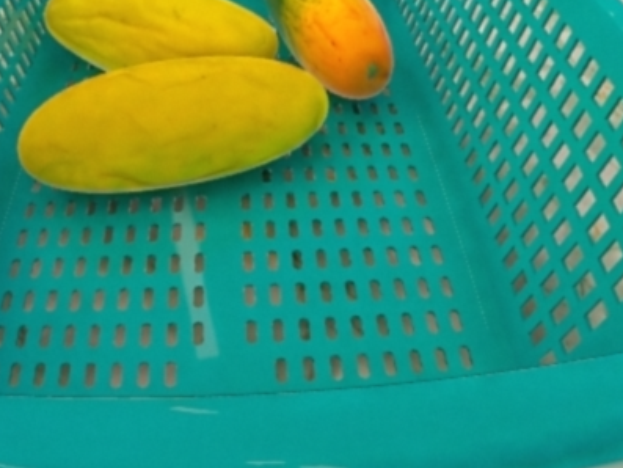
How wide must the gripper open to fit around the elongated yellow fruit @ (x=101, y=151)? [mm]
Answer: 48
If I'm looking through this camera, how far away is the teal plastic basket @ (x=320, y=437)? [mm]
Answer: 74
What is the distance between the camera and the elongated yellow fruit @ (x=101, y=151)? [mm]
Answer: 209
